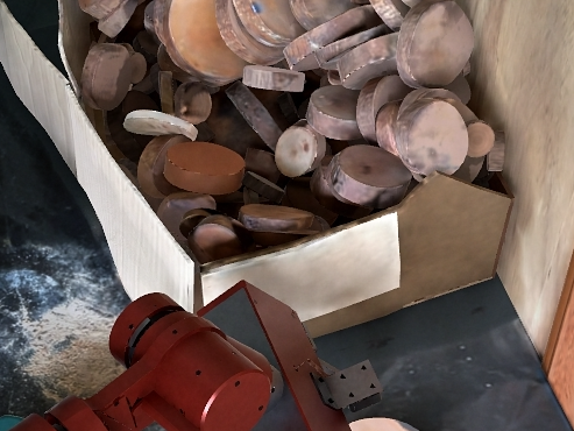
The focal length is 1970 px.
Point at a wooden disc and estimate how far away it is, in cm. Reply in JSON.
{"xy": [300, 153], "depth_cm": 155.3}
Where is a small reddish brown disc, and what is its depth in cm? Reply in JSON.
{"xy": [183, 159], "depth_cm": 151.5}
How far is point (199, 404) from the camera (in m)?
1.150
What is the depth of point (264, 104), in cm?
161.0
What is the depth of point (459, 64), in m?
1.528
